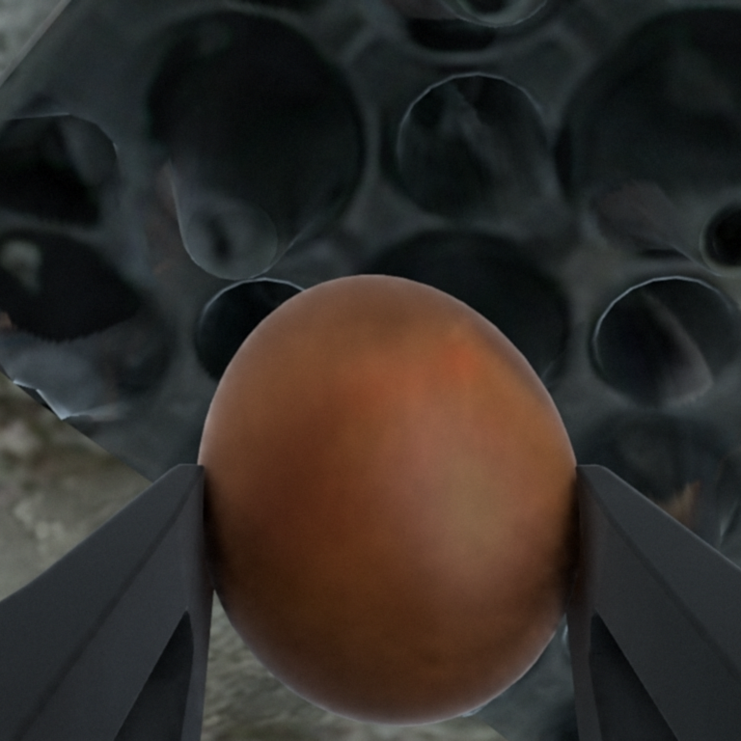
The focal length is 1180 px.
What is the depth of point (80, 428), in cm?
18.9
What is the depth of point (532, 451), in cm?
10.5
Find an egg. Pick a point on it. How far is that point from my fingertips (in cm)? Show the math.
Where the fingertips would meet: at (389, 516), depth ~ 11.7 cm
Egg: at (458, 470), depth ~ 10.0 cm
Ahead = object depth - fingertip depth = 10.0 - 11.7 = -1.7 cm
Right of the fingertips ~ 0.6 cm
Down from the fingertips ~ -0.6 cm
Total distance = sqrt(ahead**2 + right**2 + down**2) = sqrt((-1.7)**2 + 0.6**2 + (-0.6)**2) = 1.9 cm
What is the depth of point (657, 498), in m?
0.184
